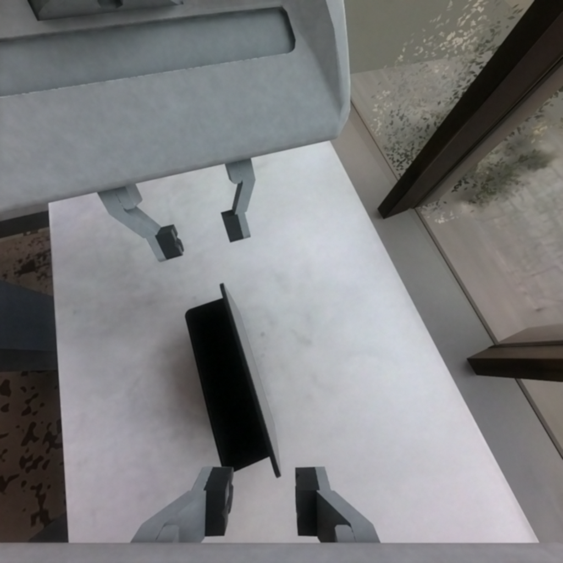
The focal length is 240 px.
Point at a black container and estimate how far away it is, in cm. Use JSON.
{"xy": [243, 397], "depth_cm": 24.1}
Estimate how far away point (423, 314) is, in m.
1.01
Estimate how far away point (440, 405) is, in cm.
25.5
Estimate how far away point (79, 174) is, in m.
0.11
